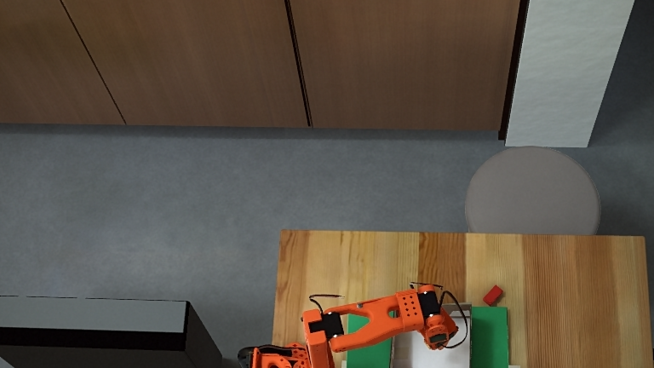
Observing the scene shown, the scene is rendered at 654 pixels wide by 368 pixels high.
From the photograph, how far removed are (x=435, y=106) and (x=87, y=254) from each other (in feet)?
2.90

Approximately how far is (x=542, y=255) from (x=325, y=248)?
35.2cm

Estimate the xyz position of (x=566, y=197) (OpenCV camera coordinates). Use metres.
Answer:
(0.483, 0.027, 2.304)

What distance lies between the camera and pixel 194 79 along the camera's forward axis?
2.50 metres

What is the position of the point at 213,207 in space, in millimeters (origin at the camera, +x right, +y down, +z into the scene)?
(-269, 56, 2708)

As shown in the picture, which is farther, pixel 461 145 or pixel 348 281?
pixel 461 145

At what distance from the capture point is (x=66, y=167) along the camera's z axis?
9.111 feet

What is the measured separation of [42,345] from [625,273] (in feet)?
3.55

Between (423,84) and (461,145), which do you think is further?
(461,145)

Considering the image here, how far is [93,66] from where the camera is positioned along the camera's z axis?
2.46 m

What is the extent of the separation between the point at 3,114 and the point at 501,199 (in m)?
1.20

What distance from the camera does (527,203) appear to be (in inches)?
90.68

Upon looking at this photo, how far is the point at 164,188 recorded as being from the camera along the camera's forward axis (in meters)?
2.74

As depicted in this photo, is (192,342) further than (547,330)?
Yes

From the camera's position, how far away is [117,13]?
2.25 m

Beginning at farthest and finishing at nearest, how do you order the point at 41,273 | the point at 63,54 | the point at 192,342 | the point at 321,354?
the point at 41,273
the point at 63,54
the point at 192,342
the point at 321,354

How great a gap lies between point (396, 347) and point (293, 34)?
0.77 meters

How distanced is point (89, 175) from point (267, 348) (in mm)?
1133

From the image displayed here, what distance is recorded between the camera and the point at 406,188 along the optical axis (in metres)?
2.69

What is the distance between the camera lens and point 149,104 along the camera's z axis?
2.62m

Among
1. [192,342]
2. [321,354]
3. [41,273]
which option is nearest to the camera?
[321,354]

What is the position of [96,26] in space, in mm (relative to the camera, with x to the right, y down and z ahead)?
(-465, -317, 2307)

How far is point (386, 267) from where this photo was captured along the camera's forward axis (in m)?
1.86
